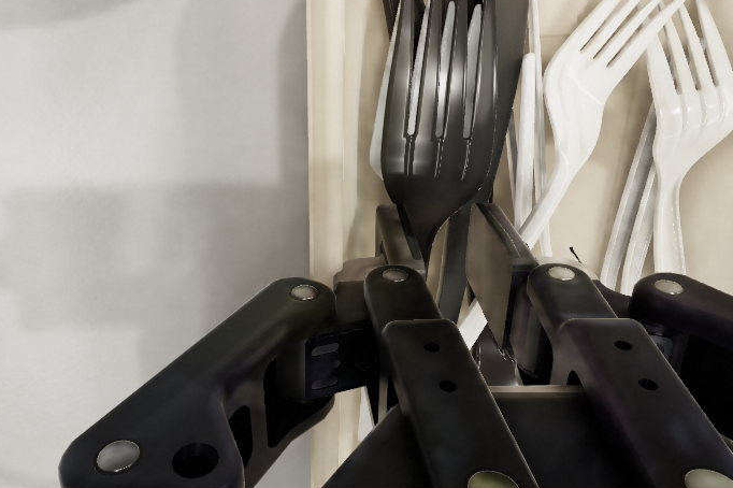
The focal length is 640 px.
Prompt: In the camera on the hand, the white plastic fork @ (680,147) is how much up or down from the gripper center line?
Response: Up by 18 mm

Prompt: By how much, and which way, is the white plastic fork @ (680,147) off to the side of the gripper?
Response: Right by 74 mm

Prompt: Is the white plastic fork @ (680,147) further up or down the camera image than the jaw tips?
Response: Up

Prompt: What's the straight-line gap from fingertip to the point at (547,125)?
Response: Approximately 55 mm

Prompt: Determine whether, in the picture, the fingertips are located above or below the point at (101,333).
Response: Above

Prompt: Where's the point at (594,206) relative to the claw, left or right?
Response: Right

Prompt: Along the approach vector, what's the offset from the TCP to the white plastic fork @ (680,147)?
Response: Approximately 21 mm

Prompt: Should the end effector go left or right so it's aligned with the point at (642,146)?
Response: Right

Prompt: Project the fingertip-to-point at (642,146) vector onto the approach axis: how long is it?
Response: Approximately 30 mm

